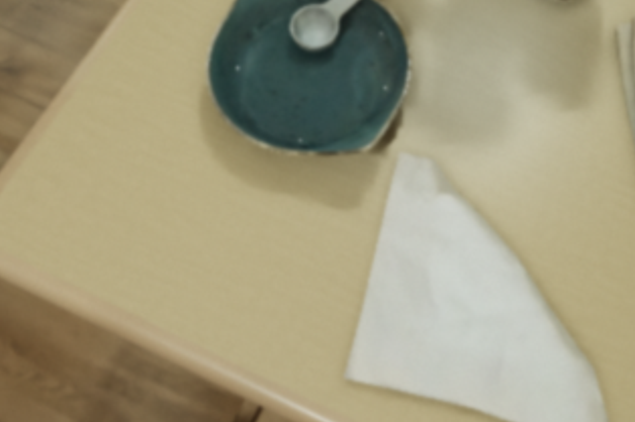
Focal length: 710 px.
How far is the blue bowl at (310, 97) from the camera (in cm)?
64.7
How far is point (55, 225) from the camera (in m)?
0.603
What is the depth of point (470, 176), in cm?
63.0
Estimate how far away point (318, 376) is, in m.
0.557
